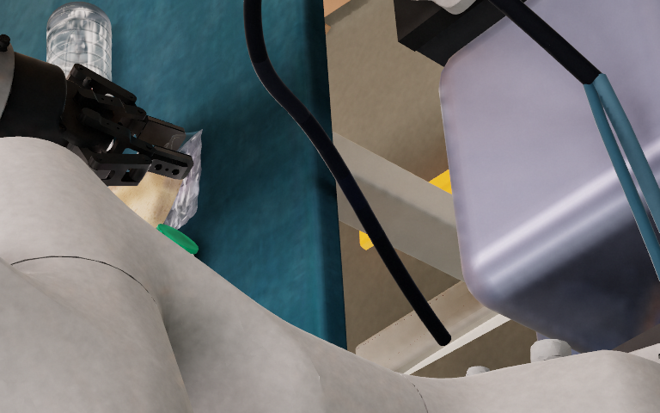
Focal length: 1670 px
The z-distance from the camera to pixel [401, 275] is 4.4 ft.
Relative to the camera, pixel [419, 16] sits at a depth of 4.0 ft.
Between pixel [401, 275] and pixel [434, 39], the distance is 0.7 ft.
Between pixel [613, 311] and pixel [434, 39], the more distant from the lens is pixel [434, 39].
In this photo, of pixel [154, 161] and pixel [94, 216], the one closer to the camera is pixel [94, 216].
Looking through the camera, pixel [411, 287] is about 4.4 ft away.
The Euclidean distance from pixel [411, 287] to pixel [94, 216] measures 2.0 ft.
